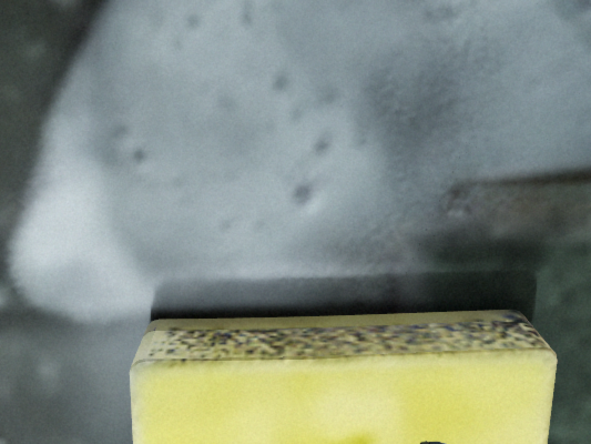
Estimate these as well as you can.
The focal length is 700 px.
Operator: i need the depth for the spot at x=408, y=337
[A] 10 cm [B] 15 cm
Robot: [B]
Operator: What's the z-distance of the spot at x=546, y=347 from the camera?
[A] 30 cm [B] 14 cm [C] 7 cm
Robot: [B]
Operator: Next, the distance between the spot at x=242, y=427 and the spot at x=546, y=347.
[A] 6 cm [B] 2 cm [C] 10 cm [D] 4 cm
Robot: [A]
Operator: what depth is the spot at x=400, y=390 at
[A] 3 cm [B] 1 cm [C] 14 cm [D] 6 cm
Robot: [C]
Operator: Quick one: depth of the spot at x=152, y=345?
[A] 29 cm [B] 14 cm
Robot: [B]
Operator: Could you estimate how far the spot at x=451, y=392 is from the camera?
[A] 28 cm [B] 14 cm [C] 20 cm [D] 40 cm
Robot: [B]
